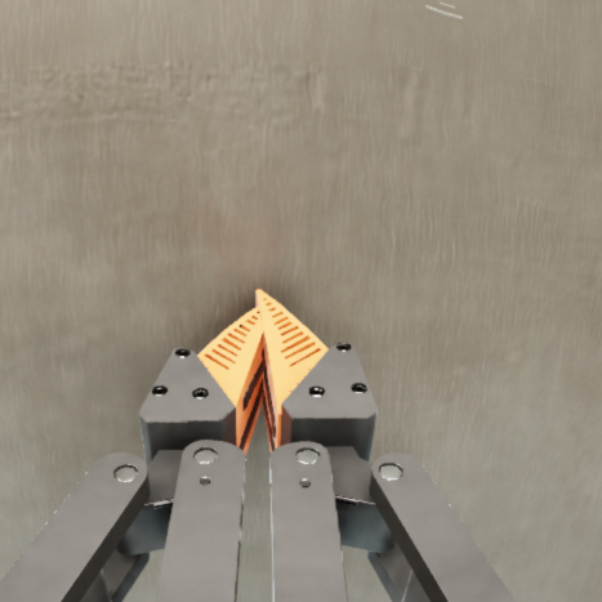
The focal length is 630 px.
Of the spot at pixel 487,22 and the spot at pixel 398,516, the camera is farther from the spot at pixel 487,22.
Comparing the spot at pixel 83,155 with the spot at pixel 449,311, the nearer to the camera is the spot at pixel 83,155.
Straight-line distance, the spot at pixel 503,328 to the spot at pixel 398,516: 12.0 centimetres.
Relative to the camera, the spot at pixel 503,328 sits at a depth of 21.9 centimetres.
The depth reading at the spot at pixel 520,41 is 18.9 centimetres.
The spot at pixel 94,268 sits 18.8 centimetres from the camera.
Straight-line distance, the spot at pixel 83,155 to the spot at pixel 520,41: 14.7 centimetres.
